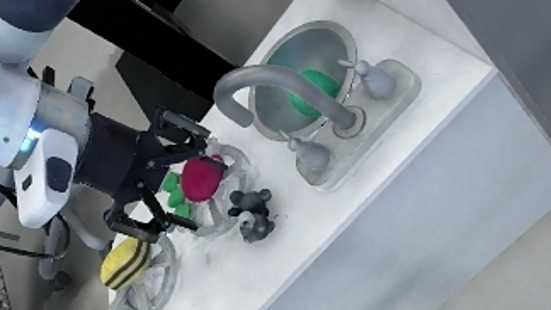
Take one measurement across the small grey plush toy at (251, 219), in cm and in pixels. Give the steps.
Physical span ≈ 5.9 cm
Endpoints: (248, 192), (254, 241)
Apparent span = √((254 − 248)² + (241 − 192)²) = 49 px
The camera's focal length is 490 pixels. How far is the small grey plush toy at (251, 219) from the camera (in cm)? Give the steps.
Distance from the camera = focal length × physical span / apparent span = 490 × 5.9 / 49 = 59.0 cm
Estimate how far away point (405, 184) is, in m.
0.535
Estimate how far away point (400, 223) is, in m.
0.583
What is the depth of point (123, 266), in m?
0.673
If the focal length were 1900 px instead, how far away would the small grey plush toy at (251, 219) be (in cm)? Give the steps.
Distance from the camera = focal length × physical span / apparent span = 1900 × 5.9 / 49 = 228.8 cm
